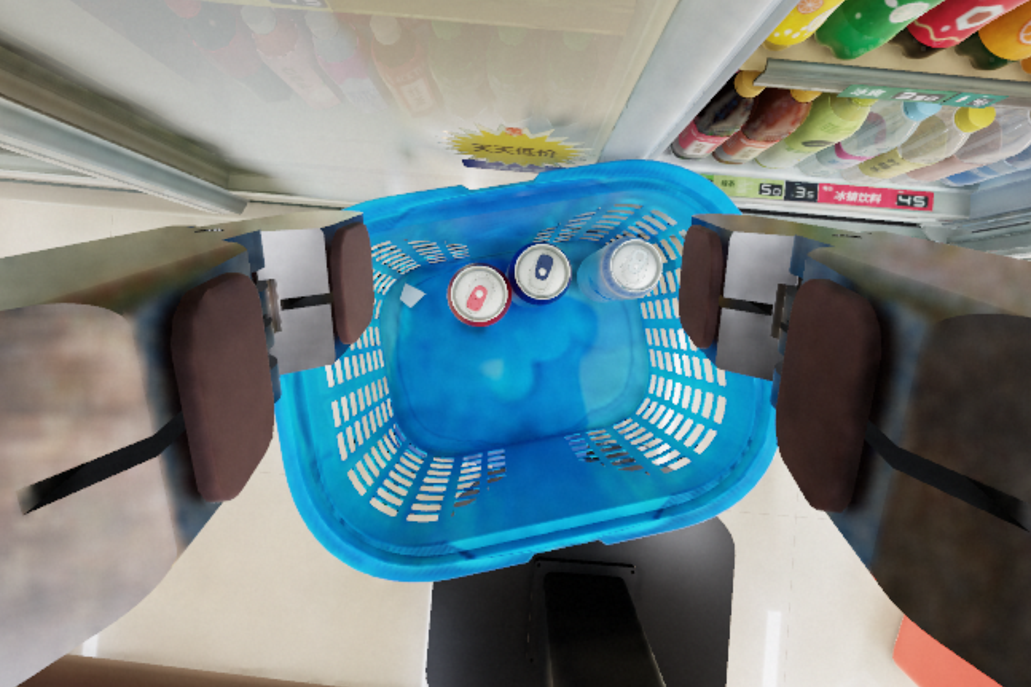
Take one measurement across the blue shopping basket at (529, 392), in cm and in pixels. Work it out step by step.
Physical size ≈ 30.3 cm
Opposite edges: (485, 188), (550, 549)
Size in the image = sqrt((550 - 485)^2 + (549 - 188)^2) = 367 px
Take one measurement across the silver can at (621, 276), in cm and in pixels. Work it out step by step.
Physical size ≈ 6.3 cm
Opposite edges: (606, 245), (633, 299)
Size in the image = sqrt((633 - 606)^2 + (299 - 245)^2) = 60 px
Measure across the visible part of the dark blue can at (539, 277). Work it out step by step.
Physical size ≈ 6.3 cm
Opposite edges: (531, 242), (546, 304)
Size in the image = sqrt((546 - 531)^2 + (304 - 242)^2) = 64 px
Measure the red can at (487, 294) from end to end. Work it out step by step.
Physical size ≈ 6.2 cm
Opposite edges: (447, 294), (511, 294)
Size in the image = 511 - 447 = 64 px
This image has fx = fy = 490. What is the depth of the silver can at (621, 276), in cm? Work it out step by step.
Depth = focal length * physical size / size in the image = 490 * 6.3 / 60 = 51.5 cm
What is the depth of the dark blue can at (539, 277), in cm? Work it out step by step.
Depth = focal length * physical size / size in the image = 490 * 6.3 / 64 = 48.2 cm
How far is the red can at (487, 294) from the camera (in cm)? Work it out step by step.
Depth = focal length * physical size / size in the image = 490 * 6.2 / 64 = 47.5 cm
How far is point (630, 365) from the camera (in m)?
0.655
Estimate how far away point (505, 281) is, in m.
0.492
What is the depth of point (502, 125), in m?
0.367
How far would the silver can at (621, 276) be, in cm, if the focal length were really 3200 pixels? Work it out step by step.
Depth = focal length * physical size / size in the image = 3200 * 6.3 / 60 = 336.0 cm
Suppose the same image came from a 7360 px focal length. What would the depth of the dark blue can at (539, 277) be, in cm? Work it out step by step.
Depth = focal length * physical size / size in the image = 7360 * 6.3 / 64 = 724.5 cm
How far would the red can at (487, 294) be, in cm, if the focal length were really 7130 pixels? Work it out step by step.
Depth = focal length * physical size / size in the image = 7130 * 6.2 / 64 = 690.7 cm
